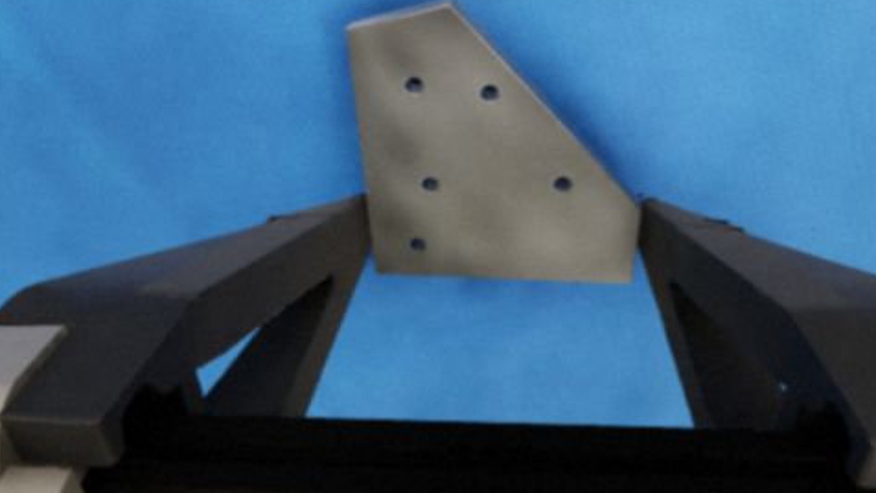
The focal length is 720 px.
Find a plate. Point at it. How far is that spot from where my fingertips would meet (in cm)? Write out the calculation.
Where the fingertips would meet: pixel (503, 208), depth ≈ 16.3 cm
Plate: pixel (446, 137), depth ≈ 14.8 cm
Forward = object depth - fingertip depth = 14.8 - 16.3 = -1.5 cm
Right of the fingertips ≈ -1.2 cm
Down from the fingertips ≈ -1.6 cm
Straight-line distance = √(forward² + right² + down²) = √((-1.5)² + (-1.2)² + (-1.6)²) = 2.5 cm
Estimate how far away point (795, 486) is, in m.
0.08
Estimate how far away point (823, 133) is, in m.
0.16
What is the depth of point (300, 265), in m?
0.13
